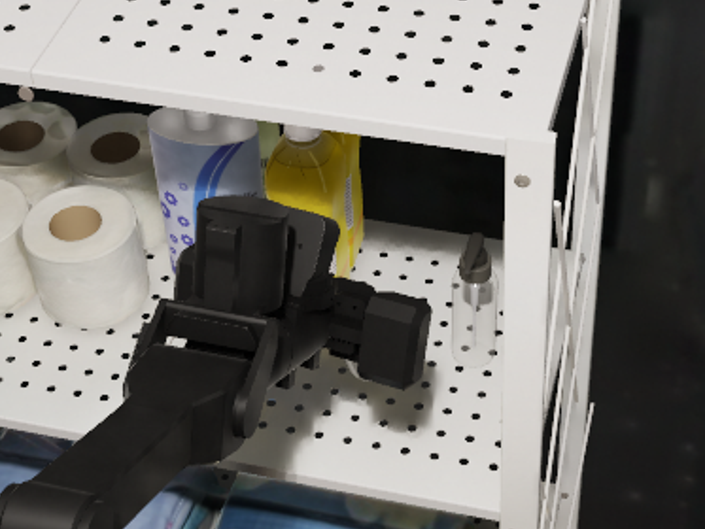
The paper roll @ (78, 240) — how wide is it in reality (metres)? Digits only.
0.10
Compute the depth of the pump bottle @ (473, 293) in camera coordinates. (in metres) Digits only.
1.24
